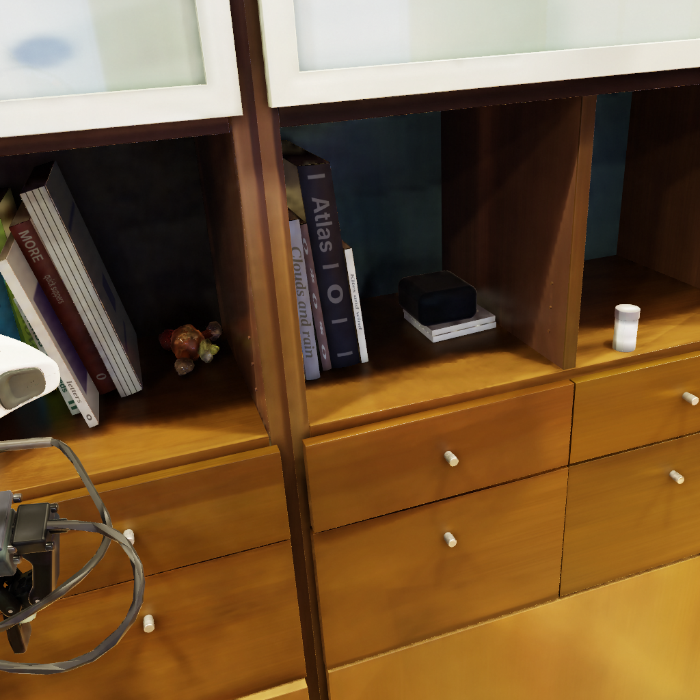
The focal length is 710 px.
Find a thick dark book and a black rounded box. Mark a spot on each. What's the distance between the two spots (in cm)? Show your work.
Thick dark book: pixel (308, 187), depth ≈ 82.5 cm
Black rounded box: pixel (458, 294), depth ≈ 98.3 cm
Gap in the image plane ≈ 22.9 cm
Depth gap = 98.3 - 82.5 = 15.8 cm
Total distance = √(gap in the image plane² + depth gap²) = √(22.9² + 15.8²) = 27.8 cm
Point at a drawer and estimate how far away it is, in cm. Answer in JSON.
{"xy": [234, 485], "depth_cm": 77.7}
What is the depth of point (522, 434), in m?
0.881
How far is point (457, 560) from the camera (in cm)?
92.8
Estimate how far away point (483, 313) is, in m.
1.023
